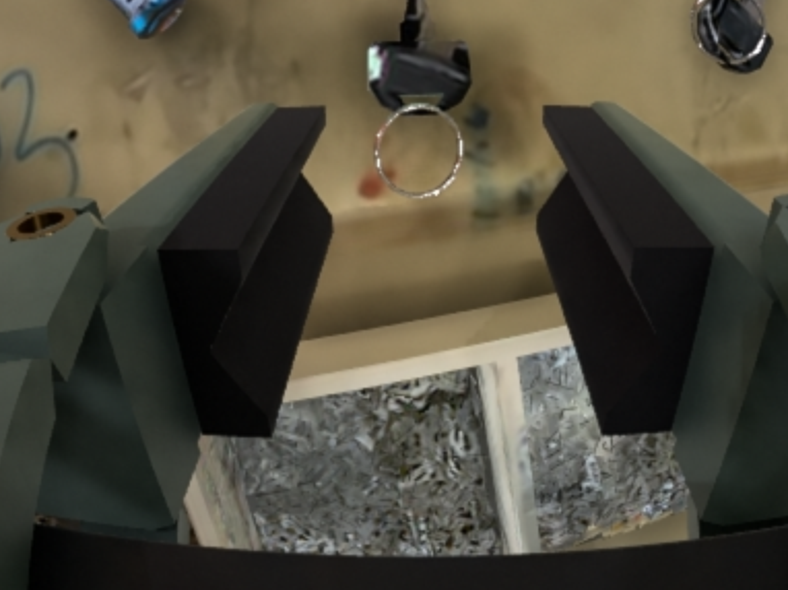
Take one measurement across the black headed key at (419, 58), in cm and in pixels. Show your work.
True size ≈ 2.7 cm
Edge pixels: (367, 58), (470, 58)
Size in the image = 470 - 367 = 103 px
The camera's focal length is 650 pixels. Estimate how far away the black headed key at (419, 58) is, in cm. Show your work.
Distance from the camera = focal length × true size / size in the image = 650 × 2.7 / 103 = 17.0 cm
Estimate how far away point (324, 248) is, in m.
0.097
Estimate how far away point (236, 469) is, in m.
0.174
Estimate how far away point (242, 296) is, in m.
0.068
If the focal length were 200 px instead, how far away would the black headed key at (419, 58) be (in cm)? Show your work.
Distance from the camera = focal length × true size / size in the image = 200 × 2.7 / 103 = 5.2 cm
